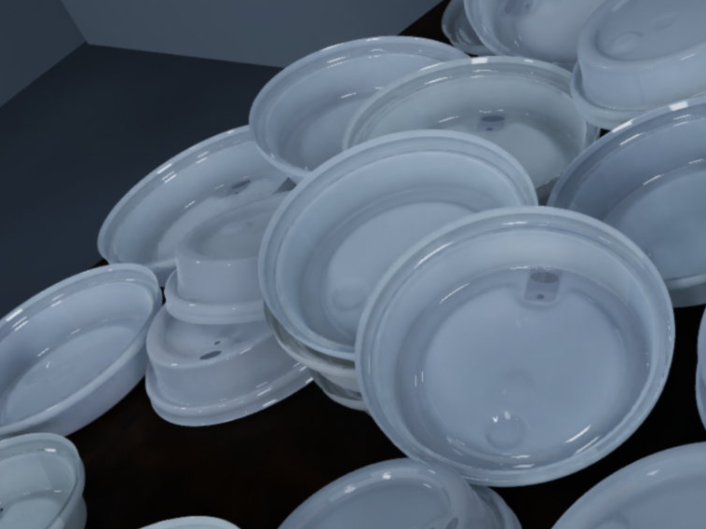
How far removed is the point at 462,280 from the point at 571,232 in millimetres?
37

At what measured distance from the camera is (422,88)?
2.372 feet

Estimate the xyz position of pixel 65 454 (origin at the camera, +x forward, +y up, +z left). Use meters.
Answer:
(0.670, -0.064, 0.097)

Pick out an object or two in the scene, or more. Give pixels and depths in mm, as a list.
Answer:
- lid (531, 408): 563 mm

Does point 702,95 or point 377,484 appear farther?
point 702,95

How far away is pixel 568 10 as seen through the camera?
752 mm

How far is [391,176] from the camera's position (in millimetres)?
651

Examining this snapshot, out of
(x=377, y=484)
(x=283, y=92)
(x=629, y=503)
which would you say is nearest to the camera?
(x=629, y=503)

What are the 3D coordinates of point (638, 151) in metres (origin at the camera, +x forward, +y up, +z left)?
(0.640, 0.036, -0.092)

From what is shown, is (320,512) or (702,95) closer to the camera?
(320,512)

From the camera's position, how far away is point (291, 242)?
0.638 meters

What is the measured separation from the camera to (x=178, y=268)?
2.271ft

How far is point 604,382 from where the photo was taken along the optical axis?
562 millimetres

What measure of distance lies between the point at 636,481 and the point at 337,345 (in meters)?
0.126

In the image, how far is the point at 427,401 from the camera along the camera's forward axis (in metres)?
0.572

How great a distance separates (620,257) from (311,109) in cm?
23.9

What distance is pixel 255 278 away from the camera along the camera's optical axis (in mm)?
665

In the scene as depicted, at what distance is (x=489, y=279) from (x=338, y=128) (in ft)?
0.617
